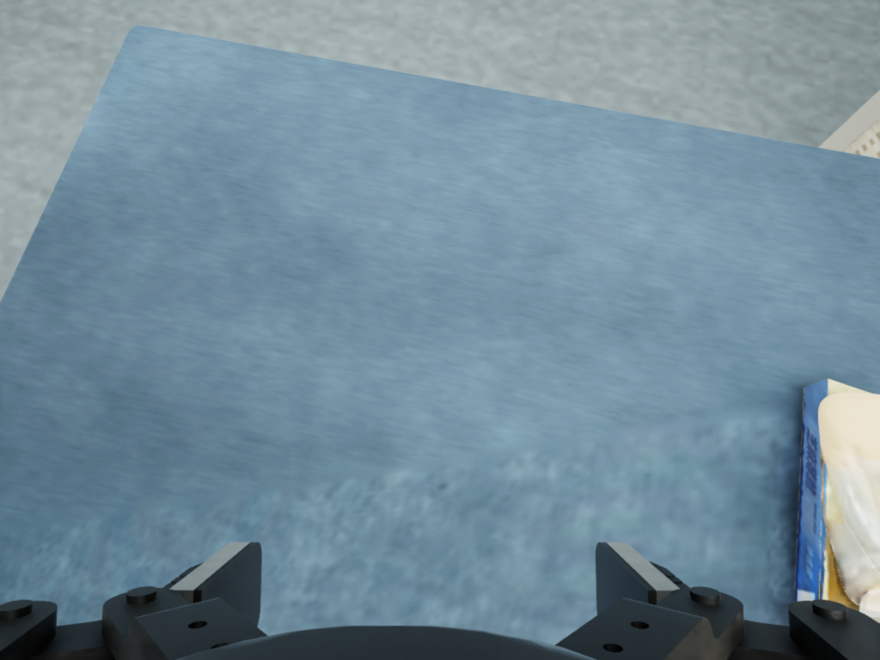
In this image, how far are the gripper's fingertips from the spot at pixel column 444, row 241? 25.7 centimeters
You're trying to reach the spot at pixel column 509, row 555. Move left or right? Right
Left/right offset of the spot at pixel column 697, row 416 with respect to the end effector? 15.8 centimeters to the right
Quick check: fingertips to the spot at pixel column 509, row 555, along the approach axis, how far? 17.3 centimeters
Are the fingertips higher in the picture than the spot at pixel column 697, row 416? Nope
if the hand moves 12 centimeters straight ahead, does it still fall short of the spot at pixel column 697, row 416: Yep
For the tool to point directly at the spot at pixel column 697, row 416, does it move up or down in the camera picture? Up
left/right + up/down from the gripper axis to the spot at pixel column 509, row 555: 4.2 centimeters to the right; 4.6 centimeters down
